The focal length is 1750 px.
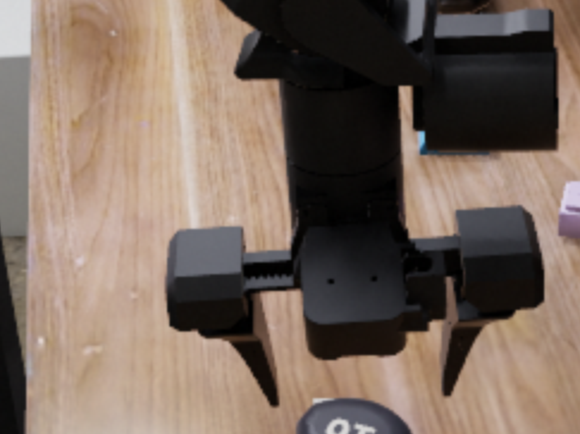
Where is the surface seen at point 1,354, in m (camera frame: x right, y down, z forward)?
(-0.265, 0.126, 1.588)

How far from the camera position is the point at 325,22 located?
77.1 cm

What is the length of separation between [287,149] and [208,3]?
55.2 centimetres

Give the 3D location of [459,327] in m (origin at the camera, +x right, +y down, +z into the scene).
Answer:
(0.086, 0.056, 0.895)

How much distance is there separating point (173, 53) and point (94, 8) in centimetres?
9.6

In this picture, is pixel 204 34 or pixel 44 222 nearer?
pixel 44 222

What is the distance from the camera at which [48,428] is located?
1.015m

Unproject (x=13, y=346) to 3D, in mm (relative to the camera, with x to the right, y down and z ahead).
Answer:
(-269, 127, 1685)

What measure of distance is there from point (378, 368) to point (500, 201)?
179 millimetres

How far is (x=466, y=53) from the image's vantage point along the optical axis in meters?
0.808

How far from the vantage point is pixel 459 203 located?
45.96 inches

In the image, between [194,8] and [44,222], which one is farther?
[194,8]

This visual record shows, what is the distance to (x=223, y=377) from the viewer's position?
104.4cm

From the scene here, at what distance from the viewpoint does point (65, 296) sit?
1106mm

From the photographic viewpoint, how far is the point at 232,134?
4.059 feet

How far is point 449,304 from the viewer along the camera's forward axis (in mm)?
909

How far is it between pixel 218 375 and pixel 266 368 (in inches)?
5.35

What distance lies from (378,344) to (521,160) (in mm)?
408

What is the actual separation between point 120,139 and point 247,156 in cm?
9.4

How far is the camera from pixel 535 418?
101.1 centimetres
